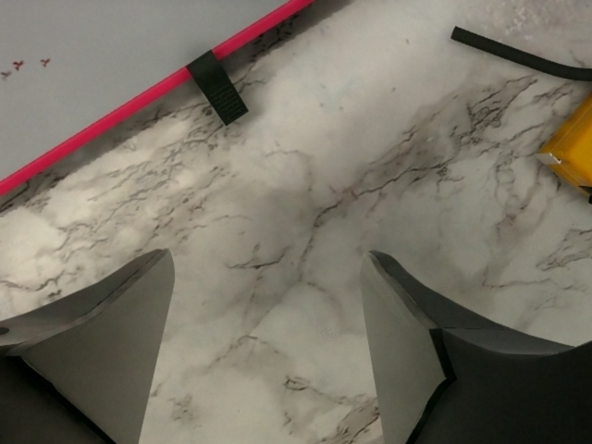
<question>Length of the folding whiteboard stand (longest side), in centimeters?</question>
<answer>3.1cm</answer>
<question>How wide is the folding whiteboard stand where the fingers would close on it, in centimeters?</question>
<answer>1.2cm</answer>
